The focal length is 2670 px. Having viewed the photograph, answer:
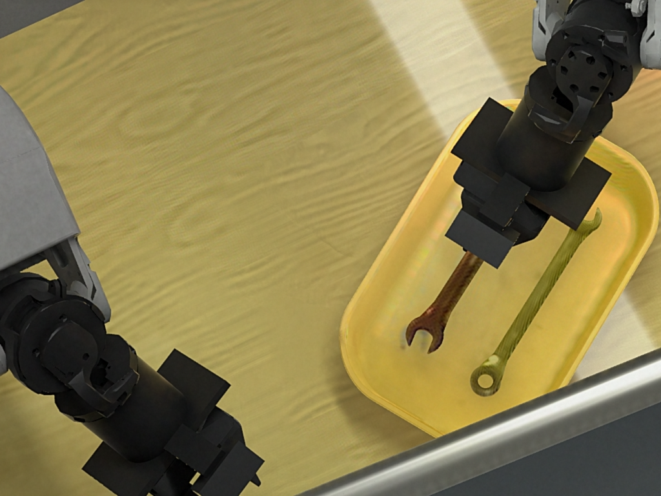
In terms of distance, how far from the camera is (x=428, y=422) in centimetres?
195.8

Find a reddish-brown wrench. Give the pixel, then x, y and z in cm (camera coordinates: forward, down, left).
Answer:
[465, 276], at (192.2, 2.0, -9.7)

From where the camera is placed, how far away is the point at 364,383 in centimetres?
192.0

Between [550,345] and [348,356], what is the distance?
0.162 m

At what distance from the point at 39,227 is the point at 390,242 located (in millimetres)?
340

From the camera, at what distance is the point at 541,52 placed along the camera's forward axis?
178.0 cm

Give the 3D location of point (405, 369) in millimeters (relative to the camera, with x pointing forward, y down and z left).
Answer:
(1972, 90, -56)

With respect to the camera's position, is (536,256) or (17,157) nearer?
(17,157)

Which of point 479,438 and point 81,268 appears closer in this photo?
point 479,438

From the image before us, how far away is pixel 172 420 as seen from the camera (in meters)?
1.740

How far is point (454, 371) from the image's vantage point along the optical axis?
1.970m

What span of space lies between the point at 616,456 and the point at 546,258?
906 mm

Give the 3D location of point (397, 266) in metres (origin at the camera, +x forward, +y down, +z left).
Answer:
(1.969, 0.014, -0.050)

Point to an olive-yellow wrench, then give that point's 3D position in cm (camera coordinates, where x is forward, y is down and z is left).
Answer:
[514,331], at (196.9, 6.2, -13.6)

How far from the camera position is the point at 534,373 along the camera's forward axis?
196.7cm

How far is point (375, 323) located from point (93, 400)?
352mm

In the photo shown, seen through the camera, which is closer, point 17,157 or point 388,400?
point 17,157

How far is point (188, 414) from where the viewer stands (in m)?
1.751

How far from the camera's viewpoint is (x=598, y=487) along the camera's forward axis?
1.156 metres
